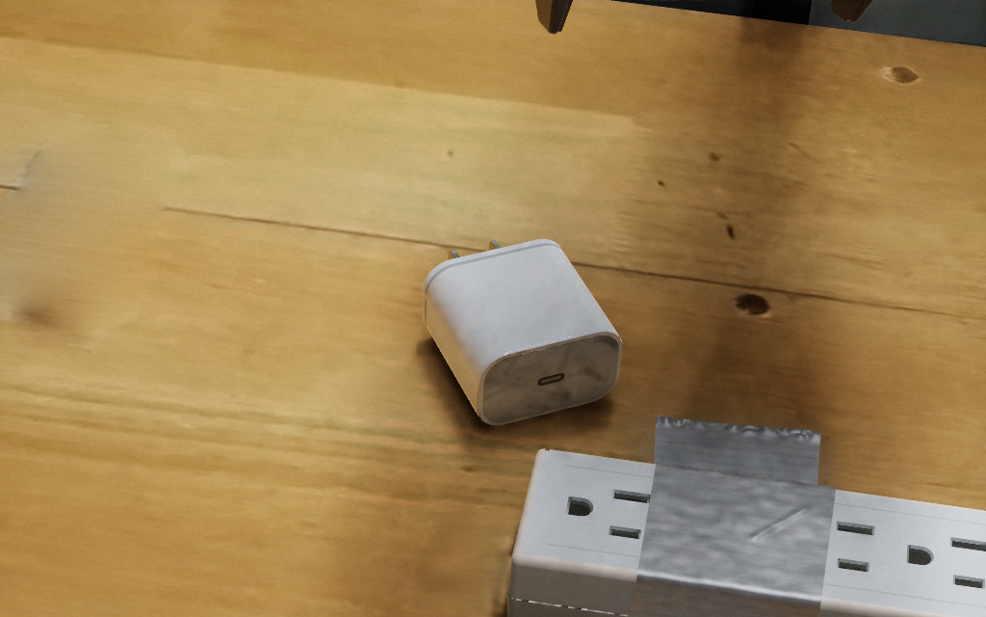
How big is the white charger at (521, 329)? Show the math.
Real span ≈ 5.0 cm
Edges: (477, 253), (567, 408)
Span in pixels = √((567 − 477)² + (408 − 253)²) = 179 px
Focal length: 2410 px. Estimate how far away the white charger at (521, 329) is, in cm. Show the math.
Distance from the camera = focal length × real span ÷ span in pixels = 2410 × 5.0 ÷ 179 = 67.3 cm
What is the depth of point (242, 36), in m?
0.796
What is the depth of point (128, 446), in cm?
64.8
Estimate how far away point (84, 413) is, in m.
0.657
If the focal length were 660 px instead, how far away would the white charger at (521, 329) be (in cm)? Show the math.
Distance from the camera = focal length × real span ÷ span in pixels = 660 × 5.0 ÷ 179 = 18.4 cm
